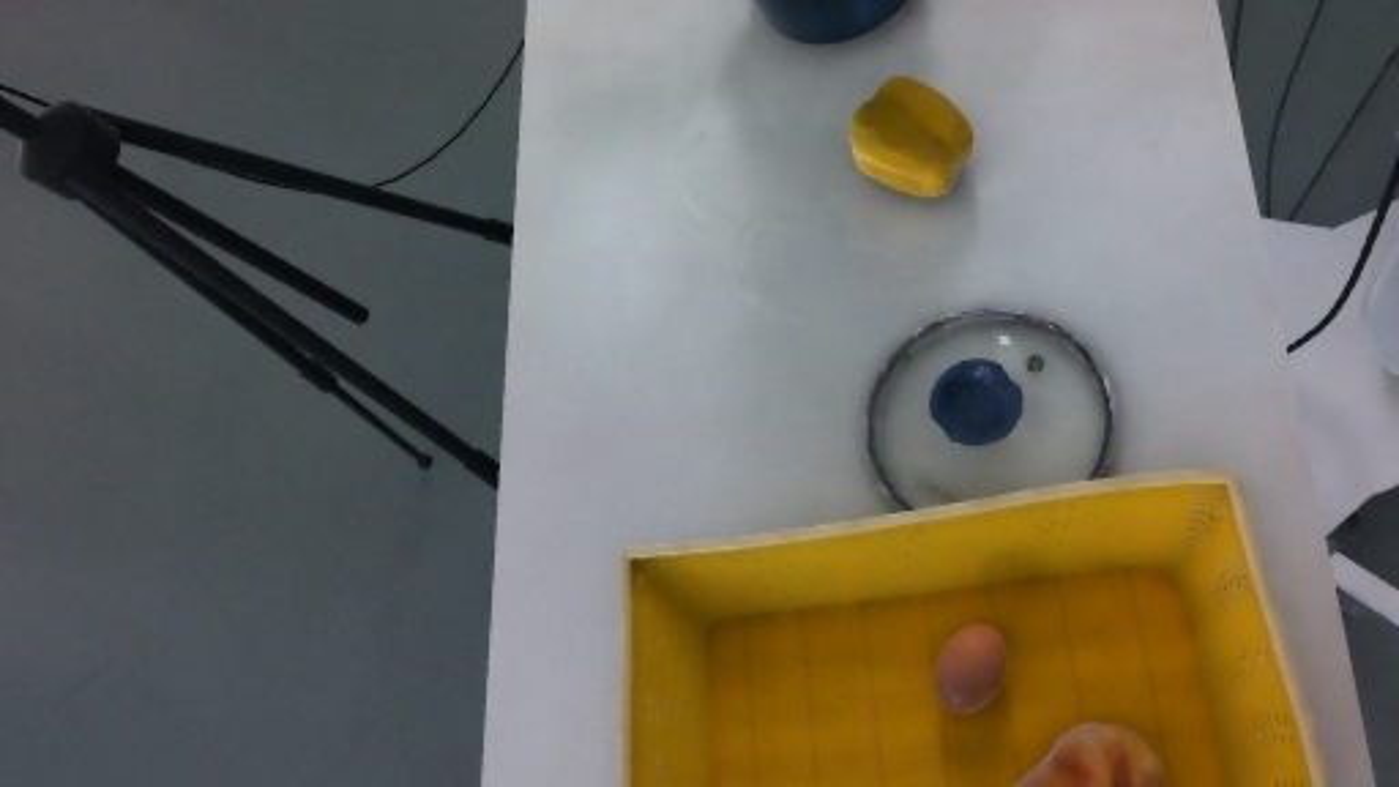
The yellow bell pepper at (908, 148) is approximately 9.0 cm in width.
The breadth of the brown egg at (963, 665) is about 4.5 cm.
In this image, the depth of the yellow bell pepper at (908, 148) is roughly 77.4 cm.
